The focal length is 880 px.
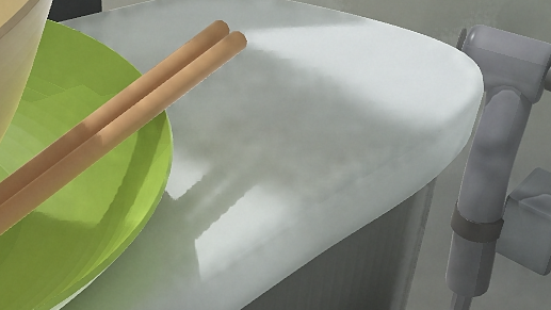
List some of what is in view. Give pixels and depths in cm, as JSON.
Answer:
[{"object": "grey bidet sprayer", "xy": [540, 221], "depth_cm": 56.6}]

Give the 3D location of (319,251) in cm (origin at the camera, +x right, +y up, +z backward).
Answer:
(1.5, -3.4, -31.6)

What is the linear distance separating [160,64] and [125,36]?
0.116 metres

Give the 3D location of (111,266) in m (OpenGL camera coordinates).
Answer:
(-0.048, -0.033, -0.259)

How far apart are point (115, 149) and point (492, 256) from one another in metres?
0.381

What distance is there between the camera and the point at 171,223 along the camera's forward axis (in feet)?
0.920

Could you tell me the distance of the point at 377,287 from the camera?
390 mm

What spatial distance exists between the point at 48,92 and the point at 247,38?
0.122 meters

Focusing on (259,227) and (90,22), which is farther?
(90,22)

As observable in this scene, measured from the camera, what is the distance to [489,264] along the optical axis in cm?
60.4

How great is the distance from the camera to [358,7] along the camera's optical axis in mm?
664

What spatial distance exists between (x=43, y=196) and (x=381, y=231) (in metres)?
0.176

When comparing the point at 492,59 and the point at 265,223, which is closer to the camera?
the point at 265,223

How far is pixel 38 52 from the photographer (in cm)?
31.5

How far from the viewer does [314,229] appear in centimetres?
30.4

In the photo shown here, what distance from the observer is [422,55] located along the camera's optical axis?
1.343 ft

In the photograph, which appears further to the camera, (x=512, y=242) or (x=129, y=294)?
(x=512, y=242)

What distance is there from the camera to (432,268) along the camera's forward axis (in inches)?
28.51
